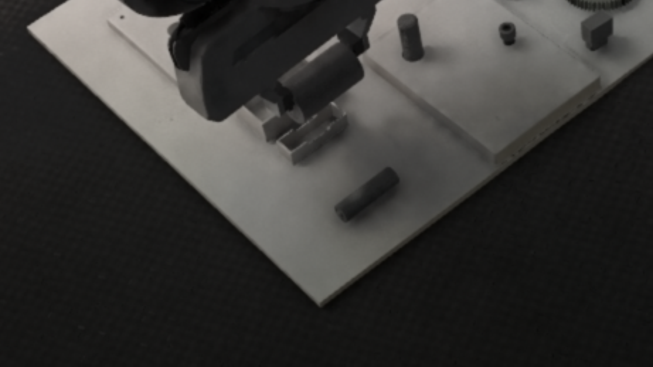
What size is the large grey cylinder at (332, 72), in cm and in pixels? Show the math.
Real size: about 5.8 cm
Opposite edges: (294, 101), (356, 55)
Apparent size = sqrt((356 - 294)^2 + (101 - 55)^2) = 77 px
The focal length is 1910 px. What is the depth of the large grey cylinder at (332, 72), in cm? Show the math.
Depth = focal length * real size / apparent size = 1910 * 5.8 / 77 = 143.9 cm
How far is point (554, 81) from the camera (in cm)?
140.1
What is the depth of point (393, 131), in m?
1.41
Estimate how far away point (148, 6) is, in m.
1.15
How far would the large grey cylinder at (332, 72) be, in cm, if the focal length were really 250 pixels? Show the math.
Depth = focal length * real size / apparent size = 250 * 5.8 / 77 = 18.8 cm
